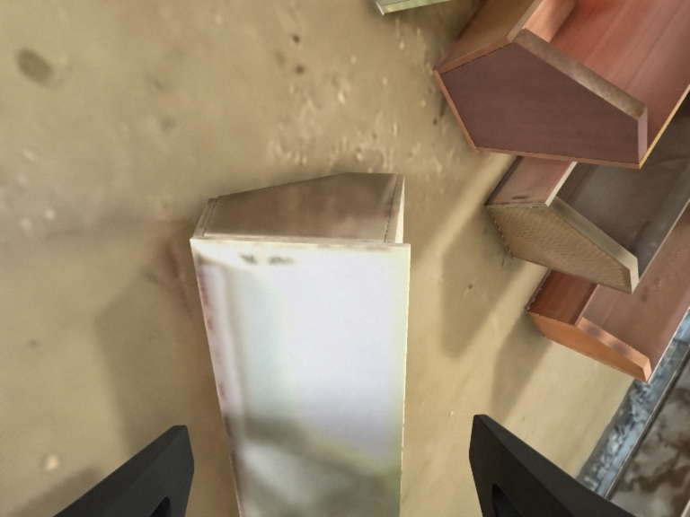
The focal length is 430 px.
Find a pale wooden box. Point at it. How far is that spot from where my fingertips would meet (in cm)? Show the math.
Where the fingertips would meet: at (332, 439), depth: about 10.3 cm
Pale wooden box: at (299, 310), depth: about 8.8 cm
Forward = object depth - fingertip depth = 8.8 - 10.3 = -1.5 cm
Right of the fingertips: about -0.6 cm
Down from the fingertips: about -3.3 cm
Distance = sqrt(forward^2 + right^2 + down^2) = sqrt((-1.5)^2 + (-0.6)^2 + (-3.3)^2) = 3.7 cm
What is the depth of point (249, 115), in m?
0.115
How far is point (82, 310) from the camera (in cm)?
10.4
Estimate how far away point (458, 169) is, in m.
0.175
